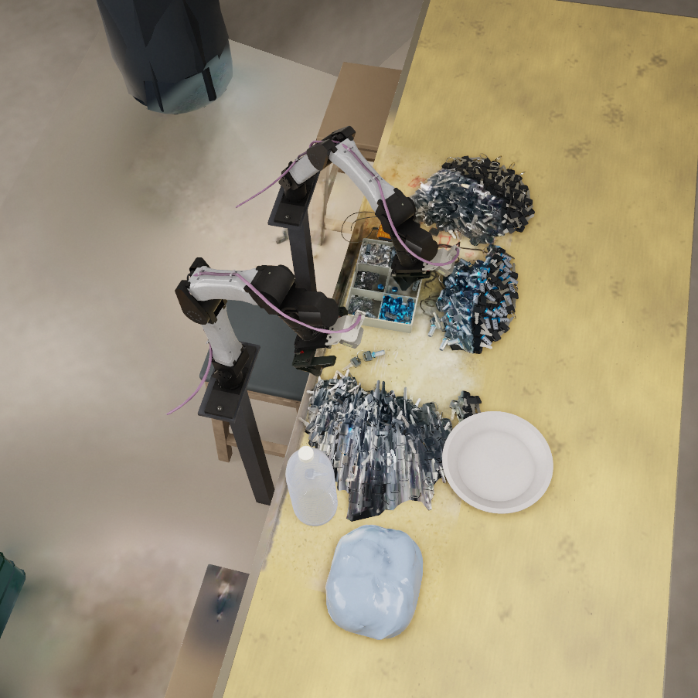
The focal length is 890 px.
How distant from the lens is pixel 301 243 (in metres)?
2.73

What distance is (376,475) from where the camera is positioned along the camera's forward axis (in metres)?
2.10

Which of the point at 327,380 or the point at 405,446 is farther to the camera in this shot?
the point at 327,380

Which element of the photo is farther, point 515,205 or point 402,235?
point 515,205

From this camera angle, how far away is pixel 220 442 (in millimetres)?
2979

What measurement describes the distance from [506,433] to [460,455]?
0.13 metres

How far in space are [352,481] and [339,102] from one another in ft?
5.13

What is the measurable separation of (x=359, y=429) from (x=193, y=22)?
2190mm

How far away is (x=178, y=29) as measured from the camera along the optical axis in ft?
11.63

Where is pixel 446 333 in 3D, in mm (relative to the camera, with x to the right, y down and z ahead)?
(254, -40, 2320)

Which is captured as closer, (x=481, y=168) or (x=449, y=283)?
(x=449, y=283)

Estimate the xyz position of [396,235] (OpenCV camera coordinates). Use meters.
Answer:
(0.112, -0.265, 2.069)

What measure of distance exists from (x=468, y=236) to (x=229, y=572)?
1.11 m

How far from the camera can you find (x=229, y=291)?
180.5 cm

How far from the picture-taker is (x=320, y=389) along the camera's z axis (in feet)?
7.30

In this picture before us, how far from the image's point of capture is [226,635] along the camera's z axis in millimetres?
2223

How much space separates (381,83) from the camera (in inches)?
124.44

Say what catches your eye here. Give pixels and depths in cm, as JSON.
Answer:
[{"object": "white dish", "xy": [512, 478], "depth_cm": 212.3}, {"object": "grey compartment box", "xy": [386, 291], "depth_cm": 239.8}, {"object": "water bottle", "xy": [314, 483], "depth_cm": 186.8}]
